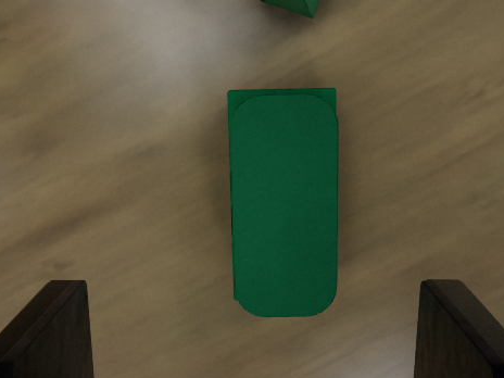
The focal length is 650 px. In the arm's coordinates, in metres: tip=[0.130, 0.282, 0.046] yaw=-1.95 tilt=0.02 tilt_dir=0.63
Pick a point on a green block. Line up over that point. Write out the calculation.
Green block: at (303, 141)
Going straight down, the gripper lands at: (257, 259)
Gap right in the picture: about 0.012 m
Gap up in the picture: about 0.032 m
Picture right, in the arm's axes = (cos(yaw), sin(yaw)) = (cos(-1.95), sin(-1.95)) = (-0.370, -0.929)
Picture up, in the arm's axes = (-sin(yaw), cos(yaw)) = (0.929, -0.370)
Move = gap right * picture right + gap up * picture up = 0.012 * (-0.370, -0.929) + 0.032 * (0.929, -0.370) = (0.025, -0.023) m
Target = tip + move = (0.130, 0.282) + (0.025, -0.023) = (0.155, 0.259) m
Distance to move = sqrt(0.025^2 + (-0.023)^2) = 0.034 m
Lined up before moving (within 0.02 m)? 0.034 >= 0.02, so no
